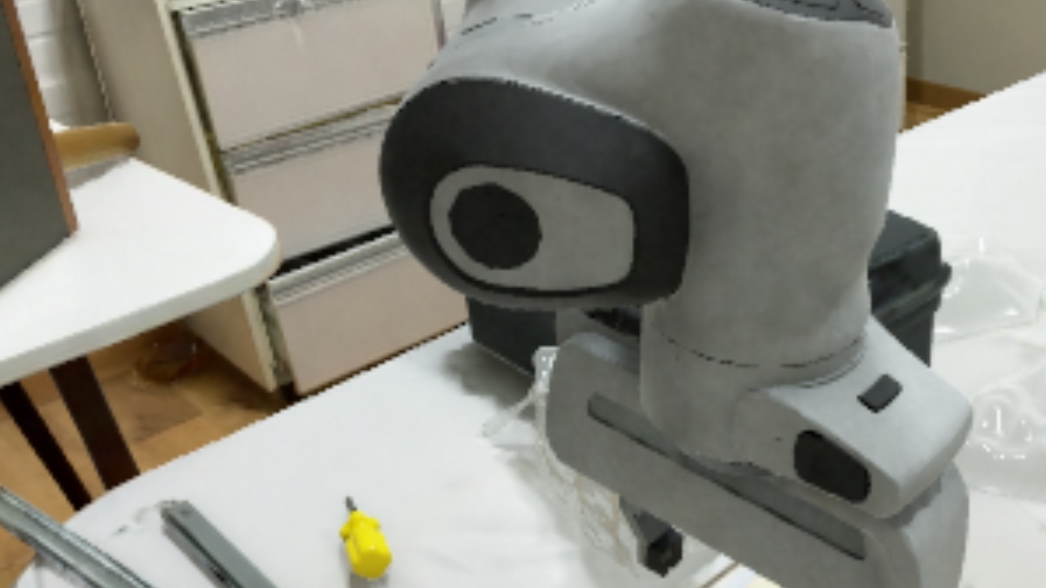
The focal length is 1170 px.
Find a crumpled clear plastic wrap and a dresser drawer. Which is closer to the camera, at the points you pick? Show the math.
Crumpled clear plastic wrap: pixel (1044, 446), depth ≈ 76.0 cm
Dresser drawer: pixel (334, 64), depth ≈ 197.1 cm
Comparison: 76.0 < 197.1
Closer: crumpled clear plastic wrap
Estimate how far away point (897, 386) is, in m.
0.44
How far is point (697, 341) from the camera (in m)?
0.42
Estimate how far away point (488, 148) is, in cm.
37.2
